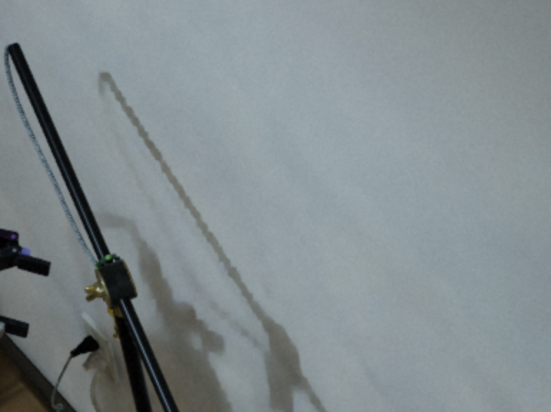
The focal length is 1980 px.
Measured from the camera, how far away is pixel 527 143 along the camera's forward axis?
5.549ft

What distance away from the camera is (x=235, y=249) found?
2.396 meters

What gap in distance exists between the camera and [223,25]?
2073mm

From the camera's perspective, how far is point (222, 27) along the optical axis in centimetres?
207.9

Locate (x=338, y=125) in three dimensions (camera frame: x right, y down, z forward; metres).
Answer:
(0.063, -0.080, 1.975)

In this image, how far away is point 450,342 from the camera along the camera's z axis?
2033 mm

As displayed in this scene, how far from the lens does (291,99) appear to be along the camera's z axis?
2034mm

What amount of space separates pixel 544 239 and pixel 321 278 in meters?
0.505

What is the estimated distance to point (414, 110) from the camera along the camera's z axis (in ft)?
5.994

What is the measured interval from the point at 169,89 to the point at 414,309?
42.9 cm

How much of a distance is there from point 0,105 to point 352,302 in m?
0.874

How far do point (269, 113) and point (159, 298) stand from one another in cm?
69.7

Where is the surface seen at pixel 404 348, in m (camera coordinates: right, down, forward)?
(0.139, 0.153, 2.137)

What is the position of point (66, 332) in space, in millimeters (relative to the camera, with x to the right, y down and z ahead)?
(-343, 208, 3238)

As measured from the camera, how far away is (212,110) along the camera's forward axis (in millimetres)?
2222

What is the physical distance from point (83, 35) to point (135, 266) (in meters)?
0.439

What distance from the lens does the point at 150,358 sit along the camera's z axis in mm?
2140
